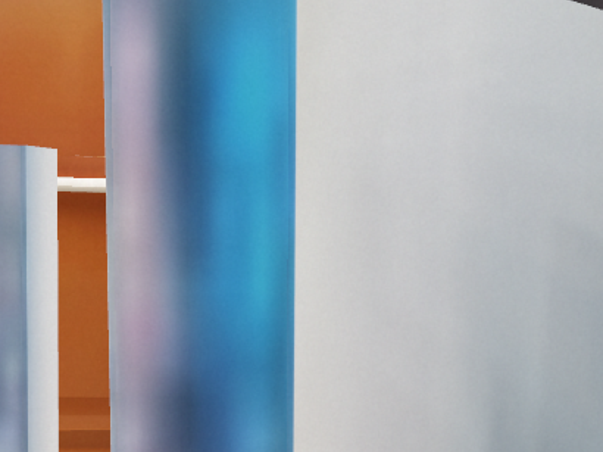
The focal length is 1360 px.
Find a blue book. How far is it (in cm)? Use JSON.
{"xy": [193, 445], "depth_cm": 14.6}
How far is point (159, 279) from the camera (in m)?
0.142
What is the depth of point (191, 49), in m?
0.138
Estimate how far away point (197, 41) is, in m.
0.137
